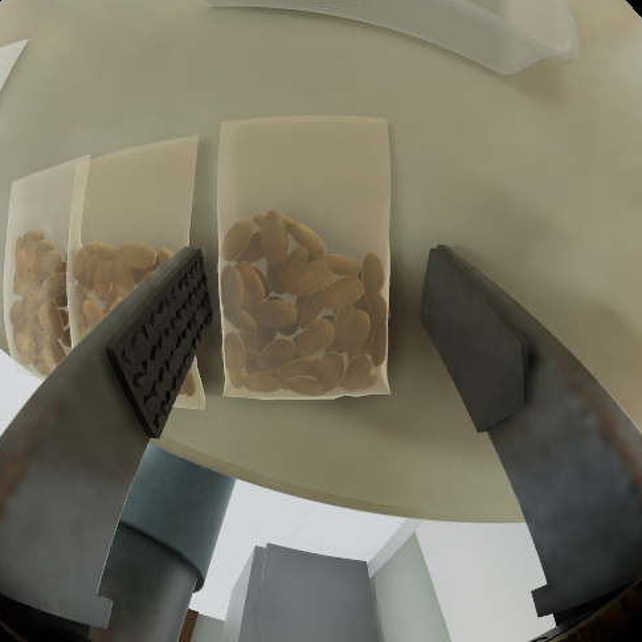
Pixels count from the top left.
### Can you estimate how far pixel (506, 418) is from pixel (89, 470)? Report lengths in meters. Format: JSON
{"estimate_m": 0.073}

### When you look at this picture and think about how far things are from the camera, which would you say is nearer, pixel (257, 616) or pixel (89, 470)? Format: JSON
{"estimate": "pixel (89, 470)"}

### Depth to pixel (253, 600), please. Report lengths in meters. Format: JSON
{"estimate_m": 0.894}

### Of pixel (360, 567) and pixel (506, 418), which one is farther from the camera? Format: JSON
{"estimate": "pixel (360, 567)"}

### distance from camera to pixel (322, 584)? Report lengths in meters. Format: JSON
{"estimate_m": 1.089}

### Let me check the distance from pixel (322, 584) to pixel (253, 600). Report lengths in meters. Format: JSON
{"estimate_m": 0.360}

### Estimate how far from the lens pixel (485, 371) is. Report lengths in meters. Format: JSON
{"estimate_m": 0.056}

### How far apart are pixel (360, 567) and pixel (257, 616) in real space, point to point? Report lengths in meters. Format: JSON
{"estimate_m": 0.649}

